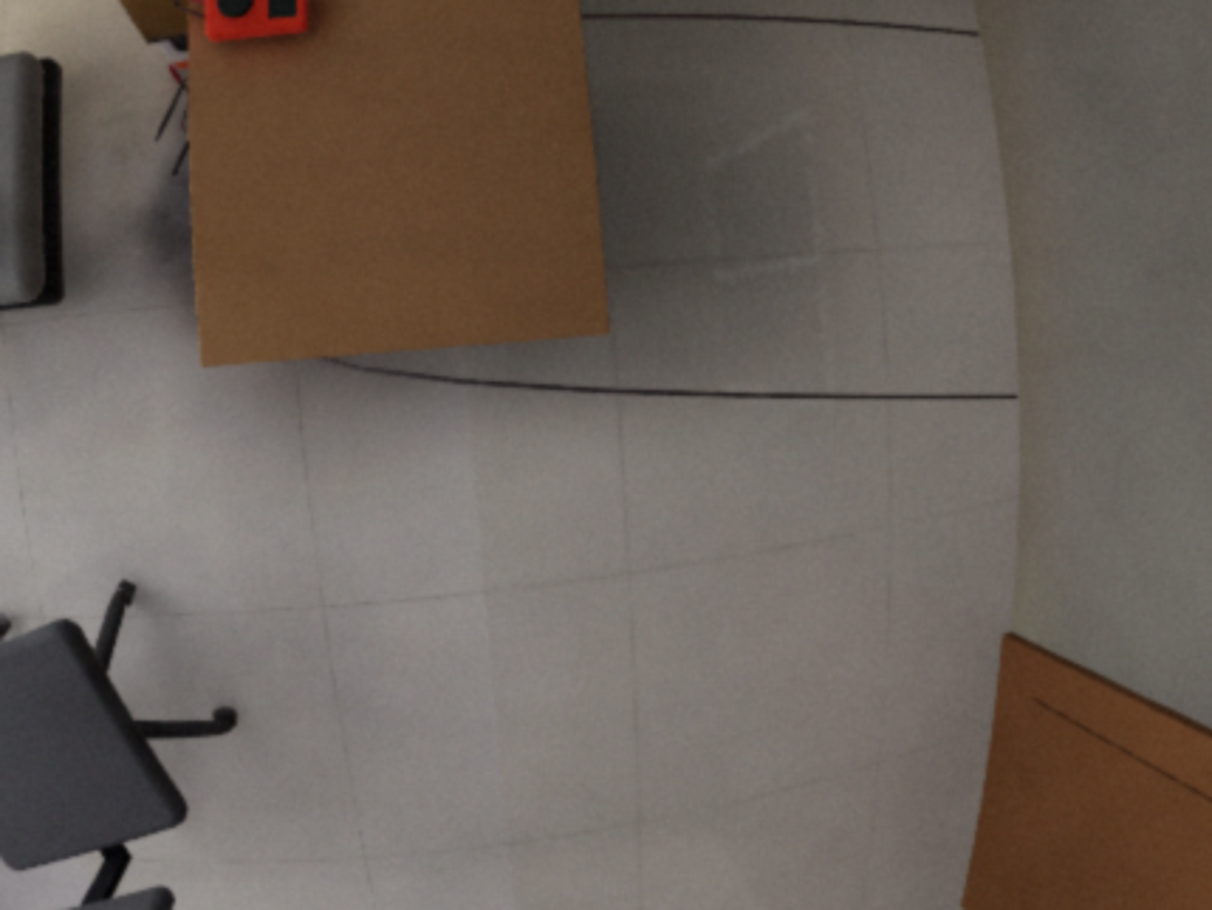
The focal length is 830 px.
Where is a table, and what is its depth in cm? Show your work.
Pixel: (476, 134)
Opposite edges: (189, 154), (593, 122)
Size in pixels = sqrt((593 - 189)^2 + (154 - 122)^2) = 405 px
Real size ≈ 50.9 cm
Depth = focal length * real size / size in pixels = 830 * 50.9 / 405 = 104.3 cm
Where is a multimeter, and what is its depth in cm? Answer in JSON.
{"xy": [244, 15], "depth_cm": 93.8}
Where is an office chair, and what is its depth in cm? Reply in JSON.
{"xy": [40, 770], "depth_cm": 112.0}
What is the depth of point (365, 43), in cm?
98.8
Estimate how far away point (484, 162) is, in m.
1.01
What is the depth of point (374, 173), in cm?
99.1
